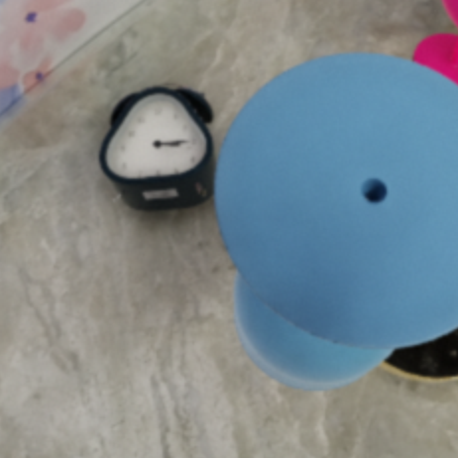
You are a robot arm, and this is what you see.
Q: Does the dark teal alarm clock measure wider than 7 cm across? (yes/no)
A: Yes.
Q: the blue wine glass @ (x=318, y=197) vs the dark teal alarm clock, which is further away
A: The dark teal alarm clock.
Q: How far is the dark teal alarm clock @ (x=169, y=135) away from the blue wine glass @ (x=318, y=197) in cm?
A: 32.0 cm.
